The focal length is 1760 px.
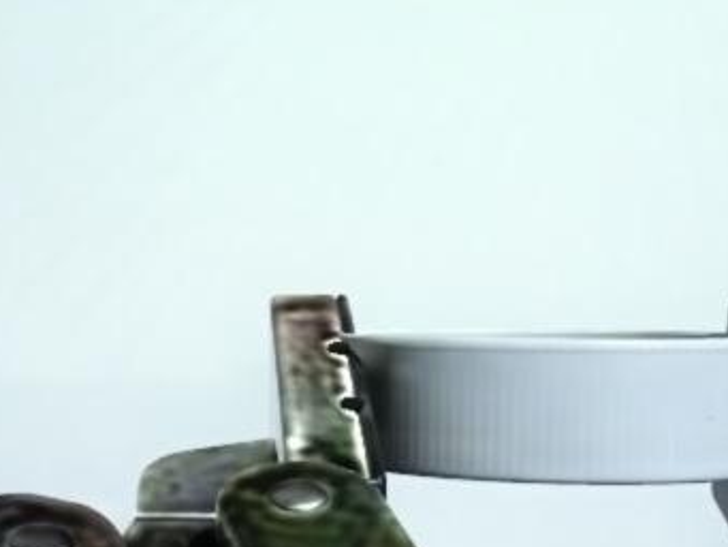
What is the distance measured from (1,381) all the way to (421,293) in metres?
0.062

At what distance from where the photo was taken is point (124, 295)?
24.2cm

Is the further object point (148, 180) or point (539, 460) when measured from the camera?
point (148, 180)

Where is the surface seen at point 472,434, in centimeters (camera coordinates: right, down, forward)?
(0.9, 1.3, 14.4)

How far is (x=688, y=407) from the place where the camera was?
0.144 metres

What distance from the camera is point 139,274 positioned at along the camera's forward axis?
0.245 meters

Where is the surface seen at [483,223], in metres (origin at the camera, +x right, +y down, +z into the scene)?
(0.018, -0.008, 0.266)

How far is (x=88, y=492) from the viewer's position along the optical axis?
0.218m

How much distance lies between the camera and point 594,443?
14.2cm

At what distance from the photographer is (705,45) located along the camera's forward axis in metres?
0.309

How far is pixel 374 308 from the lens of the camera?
0.819 ft

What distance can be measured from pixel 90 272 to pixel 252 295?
23mm

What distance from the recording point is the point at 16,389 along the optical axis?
0.227 m

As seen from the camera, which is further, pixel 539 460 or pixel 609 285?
pixel 609 285

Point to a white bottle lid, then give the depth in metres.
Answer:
(475, 411), 0.144 metres

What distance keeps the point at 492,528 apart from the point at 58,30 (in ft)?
0.359

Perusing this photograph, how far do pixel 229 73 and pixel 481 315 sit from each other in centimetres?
6.0
